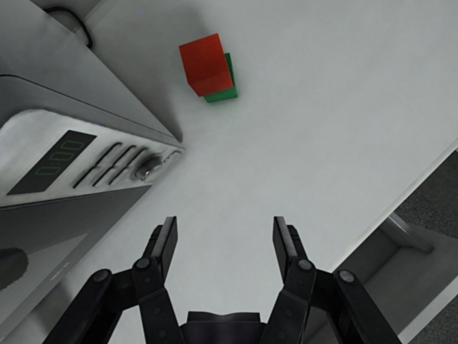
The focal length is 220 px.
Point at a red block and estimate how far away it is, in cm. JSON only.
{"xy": [203, 52], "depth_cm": 25.7}
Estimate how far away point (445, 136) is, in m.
0.30
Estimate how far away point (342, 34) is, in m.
0.34
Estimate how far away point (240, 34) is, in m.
0.36
